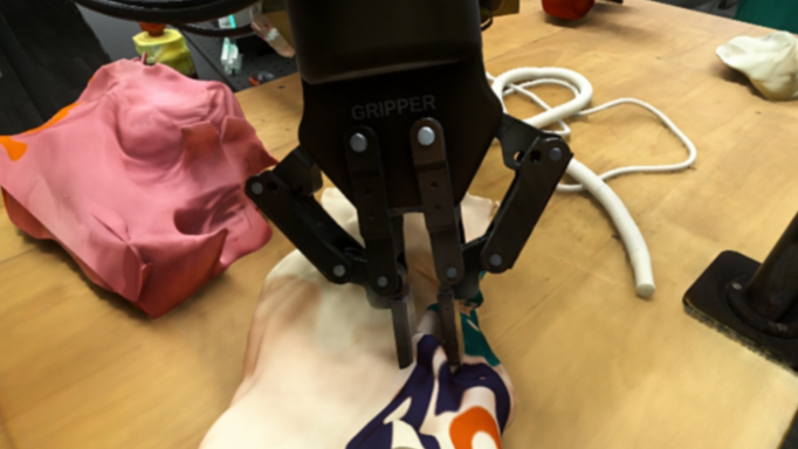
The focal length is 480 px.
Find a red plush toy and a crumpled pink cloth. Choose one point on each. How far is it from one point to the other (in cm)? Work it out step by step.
Red plush toy: pixel (568, 1), depth: about 70.1 cm
Crumpled pink cloth: pixel (140, 237), depth: about 30.2 cm
Offset in the image plane: about 51.8 cm
Depth offset = 70.1 - 30.2 = 39.9 cm
Distance = sqrt(offset in the image plane^2 + depth offset^2) = sqrt(51.8^2 + 39.9^2) = 65.4 cm
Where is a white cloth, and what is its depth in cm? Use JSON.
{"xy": [792, 74], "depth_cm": 52.4}
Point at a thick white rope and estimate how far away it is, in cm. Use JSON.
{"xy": [647, 284], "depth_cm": 32.7}
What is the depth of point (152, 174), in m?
0.36
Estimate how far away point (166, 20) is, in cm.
16.8
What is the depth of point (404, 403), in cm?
20.3
